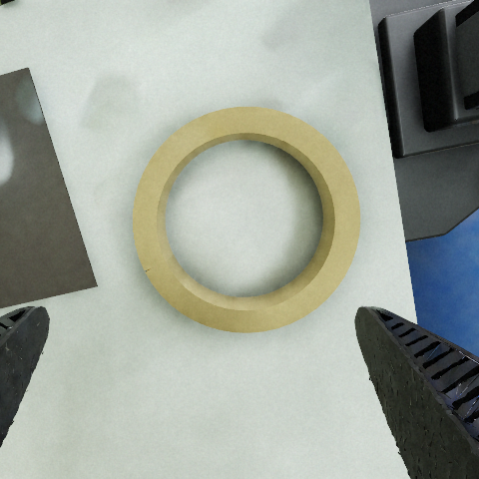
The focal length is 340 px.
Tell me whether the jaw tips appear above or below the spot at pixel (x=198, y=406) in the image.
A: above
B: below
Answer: A
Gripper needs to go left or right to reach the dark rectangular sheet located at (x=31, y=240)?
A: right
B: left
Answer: B
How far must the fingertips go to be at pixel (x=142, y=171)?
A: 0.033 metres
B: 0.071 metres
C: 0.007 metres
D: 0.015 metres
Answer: B
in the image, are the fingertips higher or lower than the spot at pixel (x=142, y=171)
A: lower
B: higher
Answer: A
